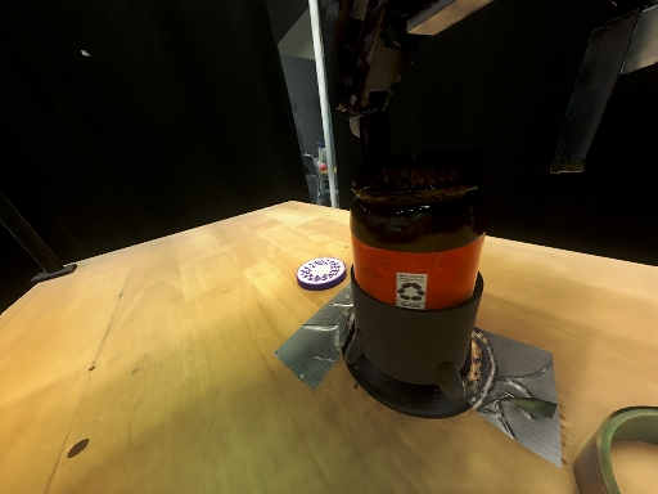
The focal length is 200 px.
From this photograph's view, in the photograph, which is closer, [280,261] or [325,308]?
[325,308]

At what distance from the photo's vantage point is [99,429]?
0.430 feet

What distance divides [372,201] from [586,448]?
0.141 m

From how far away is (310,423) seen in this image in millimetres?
118

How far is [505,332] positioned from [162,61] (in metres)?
0.817

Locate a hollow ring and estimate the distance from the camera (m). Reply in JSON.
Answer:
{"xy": [636, 420], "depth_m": 0.085}

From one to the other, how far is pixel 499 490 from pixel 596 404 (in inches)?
3.06

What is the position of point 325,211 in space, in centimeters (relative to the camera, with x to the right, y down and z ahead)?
(-0.9, -9.6, 53.2)

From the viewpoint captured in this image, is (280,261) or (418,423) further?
(280,261)

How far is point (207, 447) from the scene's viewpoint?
4.51 inches

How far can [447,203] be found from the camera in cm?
8.0

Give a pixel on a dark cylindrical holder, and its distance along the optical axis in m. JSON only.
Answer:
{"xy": [397, 371], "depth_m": 0.121}

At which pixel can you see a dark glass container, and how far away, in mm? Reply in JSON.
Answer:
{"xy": [424, 209], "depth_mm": 81}

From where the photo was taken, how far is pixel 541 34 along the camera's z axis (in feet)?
1.035

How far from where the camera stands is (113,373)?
16.8cm

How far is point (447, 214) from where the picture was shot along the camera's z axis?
79 mm

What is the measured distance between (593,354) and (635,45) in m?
0.176

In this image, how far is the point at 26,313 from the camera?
0.276 metres

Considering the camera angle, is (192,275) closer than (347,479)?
No

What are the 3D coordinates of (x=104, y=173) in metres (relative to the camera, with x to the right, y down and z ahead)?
(-0.535, -0.176, 0.467)
